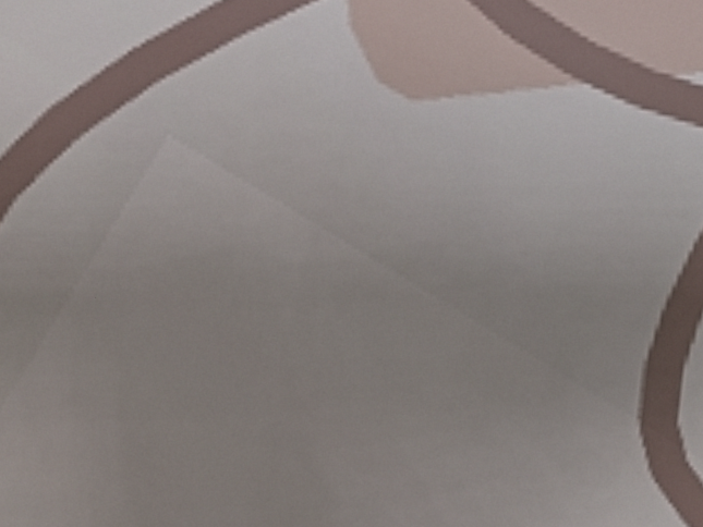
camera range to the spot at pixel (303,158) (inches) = 15.8
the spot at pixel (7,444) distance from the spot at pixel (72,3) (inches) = 4.4
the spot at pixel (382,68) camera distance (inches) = 15.6
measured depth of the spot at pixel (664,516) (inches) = 16.5
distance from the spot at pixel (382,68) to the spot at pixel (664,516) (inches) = 5.3
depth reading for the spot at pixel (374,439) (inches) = 16.5
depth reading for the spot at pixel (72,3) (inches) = 15.6
